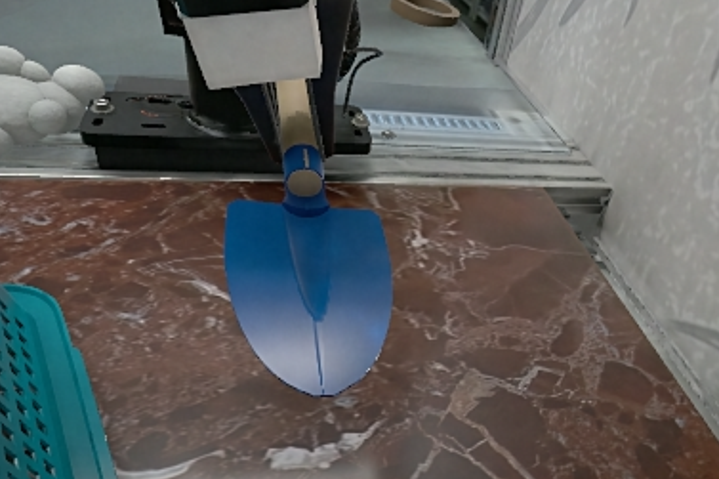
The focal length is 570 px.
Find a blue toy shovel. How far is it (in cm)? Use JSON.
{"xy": [281, 256], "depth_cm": 21.4}
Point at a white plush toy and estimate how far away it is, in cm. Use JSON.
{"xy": [10, 100], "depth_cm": 38.1}
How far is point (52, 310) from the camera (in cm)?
29.2
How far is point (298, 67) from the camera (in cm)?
15.2
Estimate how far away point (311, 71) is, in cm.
15.4
